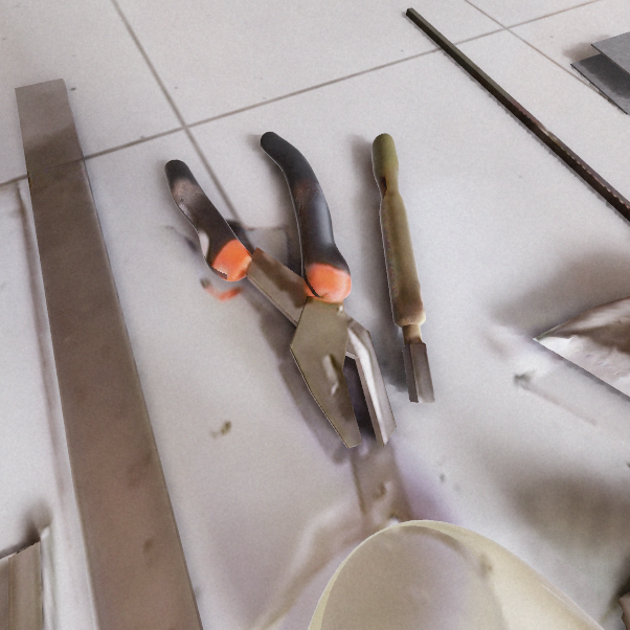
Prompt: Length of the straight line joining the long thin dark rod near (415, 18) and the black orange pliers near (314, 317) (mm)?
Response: 299 millimeters

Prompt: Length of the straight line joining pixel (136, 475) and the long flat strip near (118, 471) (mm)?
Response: 7 millimeters

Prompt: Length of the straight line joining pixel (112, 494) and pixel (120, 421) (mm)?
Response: 25 millimeters

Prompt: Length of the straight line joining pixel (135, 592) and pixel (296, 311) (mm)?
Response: 111 millimeters

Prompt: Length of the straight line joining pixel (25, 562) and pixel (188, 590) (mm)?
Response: 55 millimeters

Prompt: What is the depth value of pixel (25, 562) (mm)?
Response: 77 millimeters

